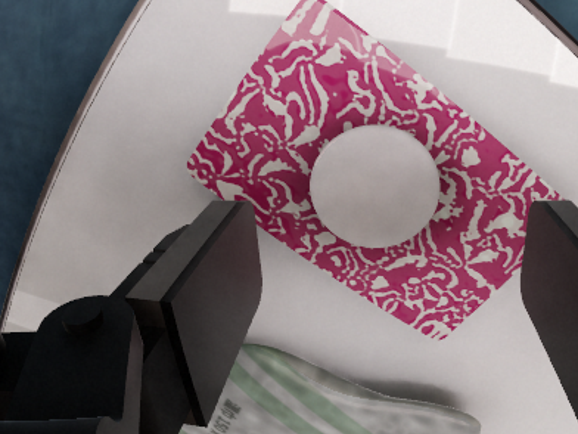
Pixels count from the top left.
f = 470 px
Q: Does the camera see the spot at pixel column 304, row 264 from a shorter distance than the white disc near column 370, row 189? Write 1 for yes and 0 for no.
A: 0
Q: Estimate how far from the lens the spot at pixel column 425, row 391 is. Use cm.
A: 14.1cm.
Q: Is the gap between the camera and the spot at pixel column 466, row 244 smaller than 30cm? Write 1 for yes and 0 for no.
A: 1
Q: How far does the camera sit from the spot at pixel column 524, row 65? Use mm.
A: 97mm.
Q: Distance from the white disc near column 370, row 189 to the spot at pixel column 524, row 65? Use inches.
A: 1.9in.
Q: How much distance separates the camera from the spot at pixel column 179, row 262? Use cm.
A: 6.5cm.
